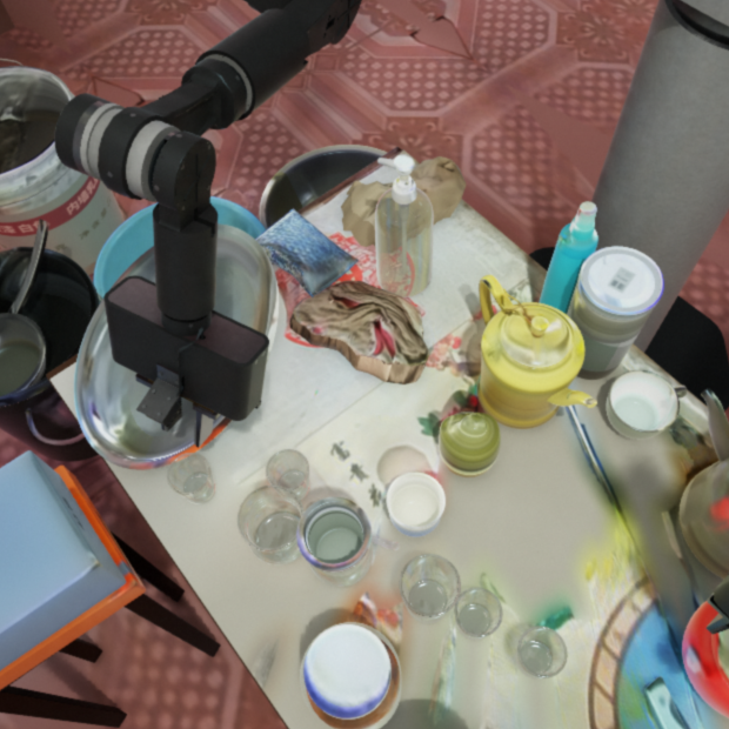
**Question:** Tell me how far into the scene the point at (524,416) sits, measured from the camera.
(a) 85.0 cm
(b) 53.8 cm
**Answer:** a

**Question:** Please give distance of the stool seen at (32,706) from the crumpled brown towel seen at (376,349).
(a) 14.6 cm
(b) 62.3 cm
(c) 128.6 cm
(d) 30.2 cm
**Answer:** b

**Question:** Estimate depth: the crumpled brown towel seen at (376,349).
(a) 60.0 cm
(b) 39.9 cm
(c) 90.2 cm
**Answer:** c

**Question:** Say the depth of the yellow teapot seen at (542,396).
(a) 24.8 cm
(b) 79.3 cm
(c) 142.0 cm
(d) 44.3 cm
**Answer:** b

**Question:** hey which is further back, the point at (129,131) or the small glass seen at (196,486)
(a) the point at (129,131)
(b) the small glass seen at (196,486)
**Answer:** b

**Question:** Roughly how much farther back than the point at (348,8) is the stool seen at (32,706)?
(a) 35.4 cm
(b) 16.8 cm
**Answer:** b

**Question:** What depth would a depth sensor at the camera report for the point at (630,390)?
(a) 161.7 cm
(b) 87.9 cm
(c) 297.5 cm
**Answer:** b

